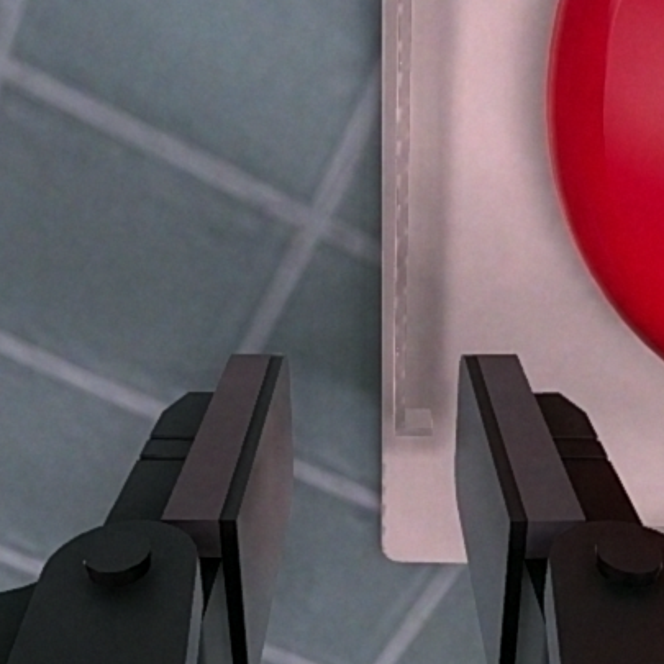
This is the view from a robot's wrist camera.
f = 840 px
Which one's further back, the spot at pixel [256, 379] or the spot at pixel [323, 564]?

spot at pixel [323, 564]

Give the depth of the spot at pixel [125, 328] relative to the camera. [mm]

130

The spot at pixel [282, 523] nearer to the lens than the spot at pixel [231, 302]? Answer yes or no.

Yes

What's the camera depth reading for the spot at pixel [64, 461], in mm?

140

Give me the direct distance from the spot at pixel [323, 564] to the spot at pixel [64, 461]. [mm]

47

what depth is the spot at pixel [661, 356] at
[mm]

113

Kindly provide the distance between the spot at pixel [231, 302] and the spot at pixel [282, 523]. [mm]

38

